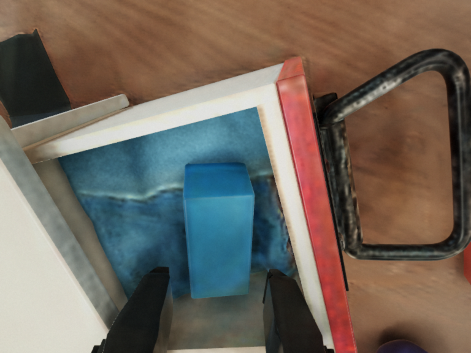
Horizontal alignment with the surface at (402, 167) requires moving which way, left or right?
Answer: right
Operator here: in the gripper camera, should I jog up or down to aim at the surface at (157, 53)?
Answer: up
Sideways adjustment for the surface at (462, 222), in cm? A rough figure will do.
Answer: right by 11cm
